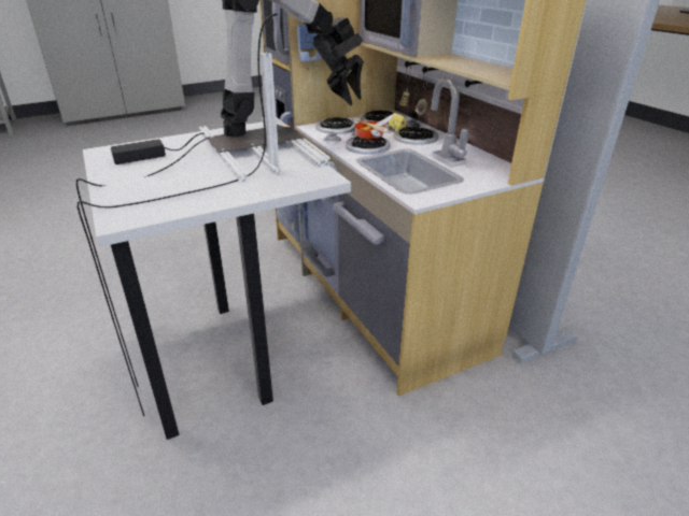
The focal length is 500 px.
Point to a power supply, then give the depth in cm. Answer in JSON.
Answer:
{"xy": [117, 151], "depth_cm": 122.9}

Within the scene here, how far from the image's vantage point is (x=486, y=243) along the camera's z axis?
1.294 m

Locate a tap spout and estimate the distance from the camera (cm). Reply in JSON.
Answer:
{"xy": [438, 86], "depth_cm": 132.3}

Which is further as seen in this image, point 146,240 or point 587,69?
point 146,240

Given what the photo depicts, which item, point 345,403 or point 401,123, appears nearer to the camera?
point 345,403

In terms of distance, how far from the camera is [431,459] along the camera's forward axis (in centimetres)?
127.4

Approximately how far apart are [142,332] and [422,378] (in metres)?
0.793

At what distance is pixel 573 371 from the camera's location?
1545 mm

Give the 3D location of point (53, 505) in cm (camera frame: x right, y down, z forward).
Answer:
(-69.2, 59.0, 114.2)

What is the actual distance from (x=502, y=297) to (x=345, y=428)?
0.578m

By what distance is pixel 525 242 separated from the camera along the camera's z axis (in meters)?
1.370

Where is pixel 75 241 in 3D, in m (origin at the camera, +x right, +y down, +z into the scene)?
(-1.214, -0.075, 2.178)

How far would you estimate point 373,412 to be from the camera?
1.397m

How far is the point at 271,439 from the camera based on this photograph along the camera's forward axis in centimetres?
131.4

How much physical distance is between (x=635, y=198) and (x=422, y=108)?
5.245 ft

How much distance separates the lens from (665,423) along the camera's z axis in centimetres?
138.8

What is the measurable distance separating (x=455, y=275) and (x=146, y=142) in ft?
2.894

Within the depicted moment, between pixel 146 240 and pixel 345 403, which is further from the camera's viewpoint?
pixel 146 240

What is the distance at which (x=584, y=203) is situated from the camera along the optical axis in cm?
128.8

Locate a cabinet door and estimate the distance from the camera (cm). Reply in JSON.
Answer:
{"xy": [375, 301], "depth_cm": 143.0}
